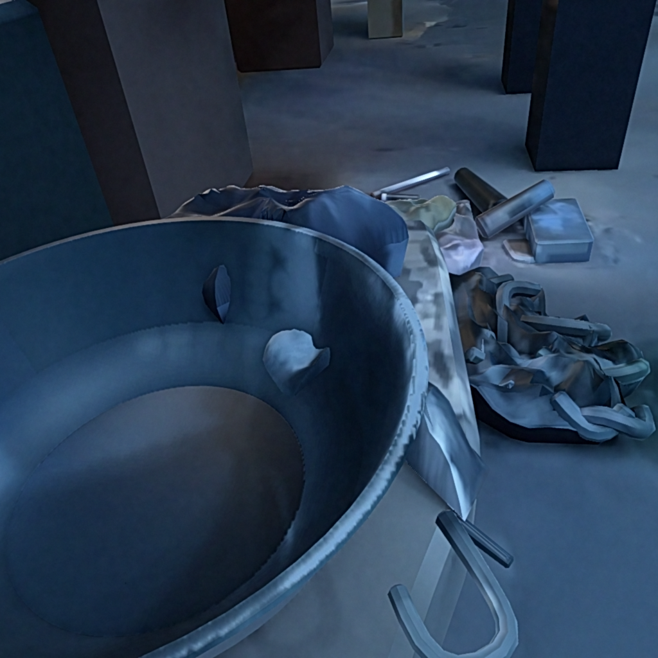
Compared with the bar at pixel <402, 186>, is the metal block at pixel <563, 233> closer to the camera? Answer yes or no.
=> Yes
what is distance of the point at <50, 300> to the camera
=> Approx. 41.8 cm
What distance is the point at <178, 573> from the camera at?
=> Approx. 31.4 cm
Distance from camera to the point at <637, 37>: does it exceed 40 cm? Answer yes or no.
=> Yes
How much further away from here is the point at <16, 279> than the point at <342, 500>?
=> Approx. 9.5 cm
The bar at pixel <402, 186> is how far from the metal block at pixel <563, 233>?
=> Approx. 32.2 cm
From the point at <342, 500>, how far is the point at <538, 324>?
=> Approx. 37.3 cm
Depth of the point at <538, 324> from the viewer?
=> Approx. 59.7 cm
